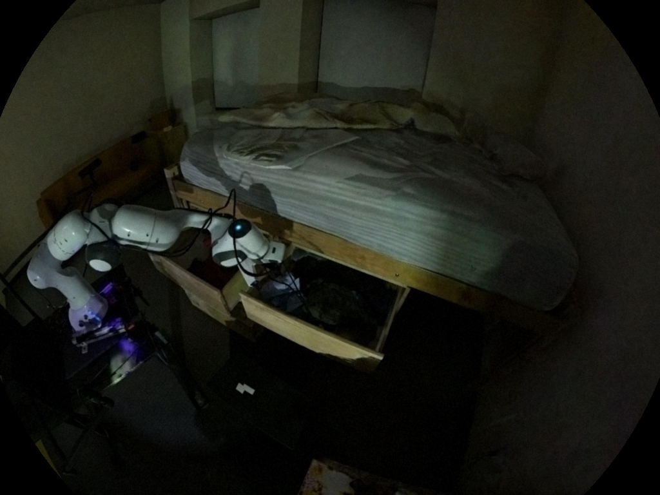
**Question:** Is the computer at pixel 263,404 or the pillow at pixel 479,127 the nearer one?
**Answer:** From the camera's viewpoint, the closer of the computer at pixel 263,404 and the pillow at pixel 479,127 is the computer.

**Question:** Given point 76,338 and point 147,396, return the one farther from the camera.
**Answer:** Between point 147,396 and point 76,338, the one that lies farther from the camera is point 147,396.

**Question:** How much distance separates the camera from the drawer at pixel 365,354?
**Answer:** The estimated depth of the drawer at pixel 365,354 from the camera is 82.1 cm.

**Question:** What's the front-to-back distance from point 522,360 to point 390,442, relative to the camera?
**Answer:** Measured from the camera, point 390,442 sits behind point 522,360 by 21.8 cm.

